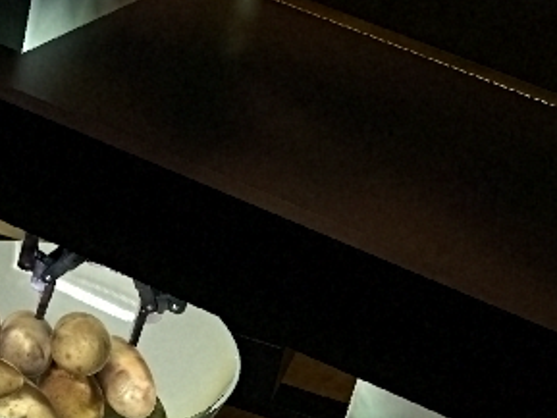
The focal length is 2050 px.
### Camera-to-pixel (438, 52) range in cm? Answer in JSON.
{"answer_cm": 117.6}

### Camera-to-brown potato located at (93, 349) range in cm? Answer in JSON.
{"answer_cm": 162.9}

### Camera-to-pixel (39, 14) range in cm? Answer in JSON.
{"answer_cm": 104.5}

### Camera-to-pixel (184, 81) range in cm? Answer in JSON.
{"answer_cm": 105.6}

### Camera-to-pixel (521, 176) range in cm? Answer in JSON.
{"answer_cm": 104.4}

### Camera-to-pixel (450, 245) range in cm? Answer in JSON.
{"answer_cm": 95.2}

### For pixel (184, 41) and pixel (62, 370), which is farther from the camera? Answer in JSON.
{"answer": "pixel (62, 370)"}

